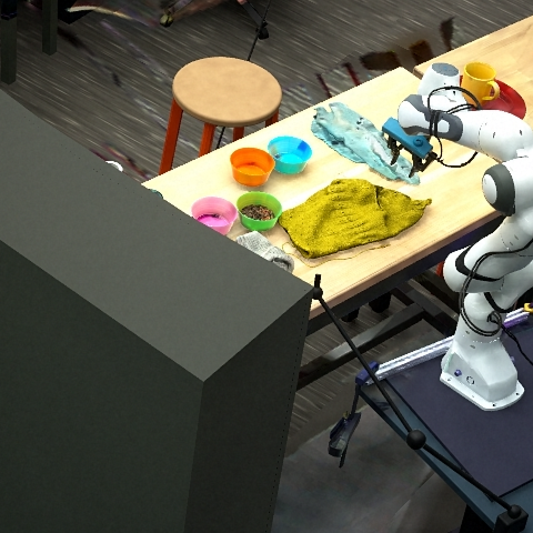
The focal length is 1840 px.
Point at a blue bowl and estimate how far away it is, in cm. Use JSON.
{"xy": [287, 152], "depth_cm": 488.7}
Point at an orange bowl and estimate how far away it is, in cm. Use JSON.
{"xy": [247, 174], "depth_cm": 472.0}
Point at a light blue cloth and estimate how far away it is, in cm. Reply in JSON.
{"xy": [373, 152], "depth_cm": 493.0}
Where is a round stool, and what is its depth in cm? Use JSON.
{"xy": [214, 81], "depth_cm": 561.9}
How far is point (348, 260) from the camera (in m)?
4.599
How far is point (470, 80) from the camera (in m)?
5.120
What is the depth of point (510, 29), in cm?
551.9
